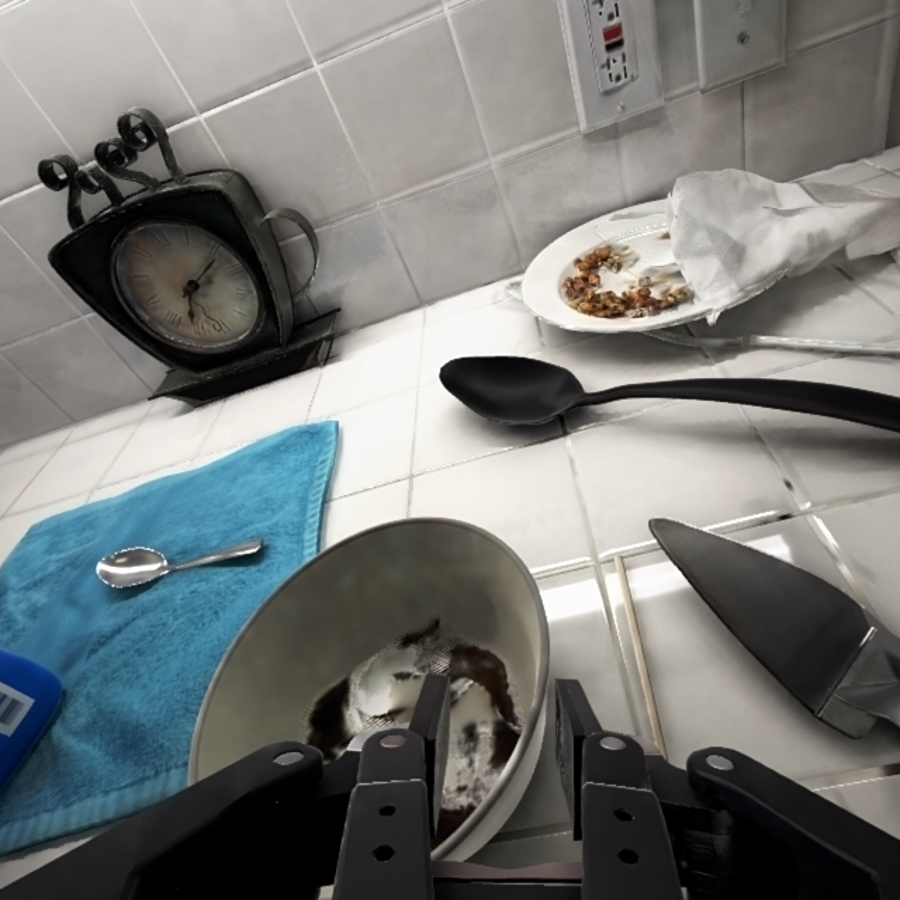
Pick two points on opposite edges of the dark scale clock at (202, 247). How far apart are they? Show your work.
Physical size: about 18.5 cm
Endpoints: (103, 319), (262, 204)
Size in the image = sqrt((262 - 103)^2 + (319 - 204)^2) = 196 px
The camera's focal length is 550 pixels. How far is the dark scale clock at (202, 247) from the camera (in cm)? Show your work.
Depth = focal length * physical size / size in the image = 550 * 18.5 / 196 = 51.9 cm
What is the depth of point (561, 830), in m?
0.210
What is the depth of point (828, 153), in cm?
51.0
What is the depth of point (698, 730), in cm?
22.0
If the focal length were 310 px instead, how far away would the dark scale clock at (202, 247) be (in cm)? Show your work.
Depth = focal length * physical size / size in the image = 310 * 18.5 / 196 = 29.3 cm
